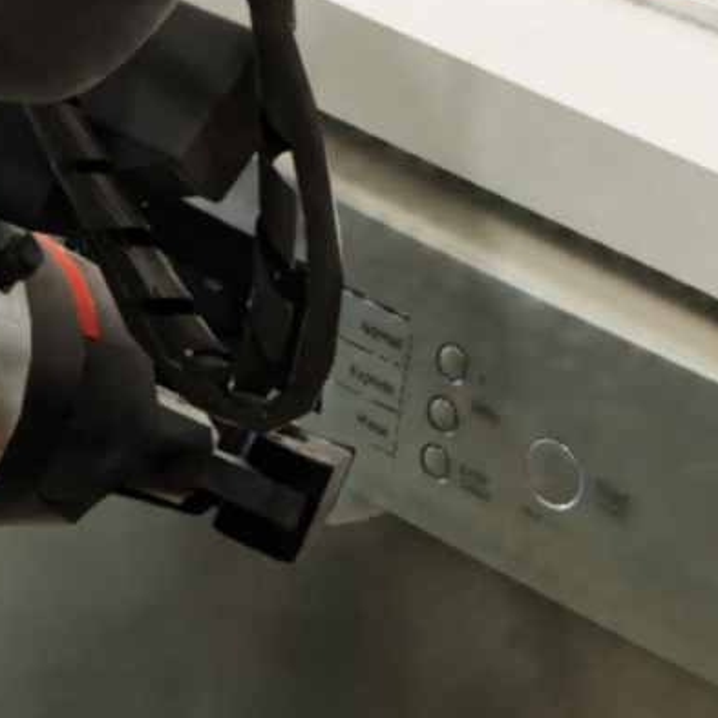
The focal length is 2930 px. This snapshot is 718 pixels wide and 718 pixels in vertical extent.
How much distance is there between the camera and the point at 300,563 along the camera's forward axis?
3.187ft

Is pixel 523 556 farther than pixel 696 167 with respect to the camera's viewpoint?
Yes

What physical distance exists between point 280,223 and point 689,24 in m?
0.282

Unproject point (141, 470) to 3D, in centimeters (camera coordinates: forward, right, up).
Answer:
(70.2, -5.2, -2.7)

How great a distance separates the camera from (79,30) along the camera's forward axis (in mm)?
535

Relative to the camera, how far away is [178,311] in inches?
25.46

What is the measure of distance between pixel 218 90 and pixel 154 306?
0.049m

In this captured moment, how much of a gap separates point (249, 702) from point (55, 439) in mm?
372

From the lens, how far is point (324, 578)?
38.02 inches

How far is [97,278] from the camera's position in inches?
27.49

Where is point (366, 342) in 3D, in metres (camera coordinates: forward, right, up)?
(0.894, 0.002, 0.005)

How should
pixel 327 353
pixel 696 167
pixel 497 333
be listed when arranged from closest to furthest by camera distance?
pixel 327 353
pixel 696 167
pixel 497 333

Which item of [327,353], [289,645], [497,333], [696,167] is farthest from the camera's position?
[289,645]

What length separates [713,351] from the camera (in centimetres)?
82.2

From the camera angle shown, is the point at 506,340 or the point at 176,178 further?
the point at 506,340

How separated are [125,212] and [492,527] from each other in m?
0.274

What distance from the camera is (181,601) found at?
102.8 centimetres

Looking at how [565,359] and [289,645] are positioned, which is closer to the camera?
[565,359]

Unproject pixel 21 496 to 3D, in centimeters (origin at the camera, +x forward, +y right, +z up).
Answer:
(67.4, -7.8, -3.1)

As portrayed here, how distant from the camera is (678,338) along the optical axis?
2.713 ft

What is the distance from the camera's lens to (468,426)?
875 millimetres

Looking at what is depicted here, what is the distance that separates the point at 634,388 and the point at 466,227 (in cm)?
7.9

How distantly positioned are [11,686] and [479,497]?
0.321 metres
